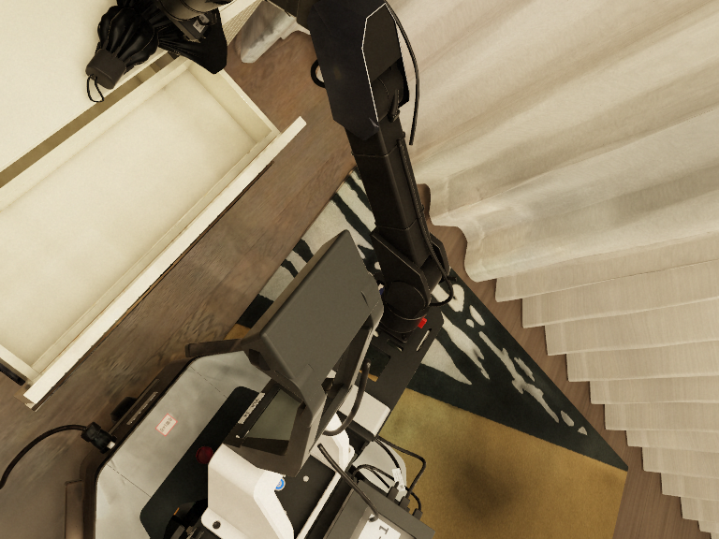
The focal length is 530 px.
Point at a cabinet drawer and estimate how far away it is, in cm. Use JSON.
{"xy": [112, 218], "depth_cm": 82.7}
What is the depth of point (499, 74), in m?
1.315
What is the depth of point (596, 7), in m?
1.103
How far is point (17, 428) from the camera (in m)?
0.966
